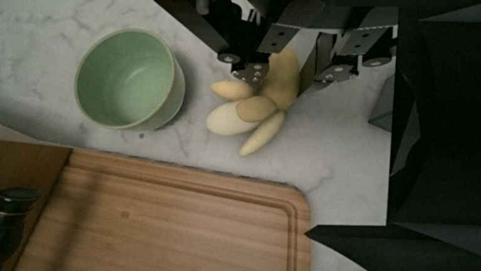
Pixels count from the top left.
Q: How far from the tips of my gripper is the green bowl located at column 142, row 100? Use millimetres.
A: 177 millimeters
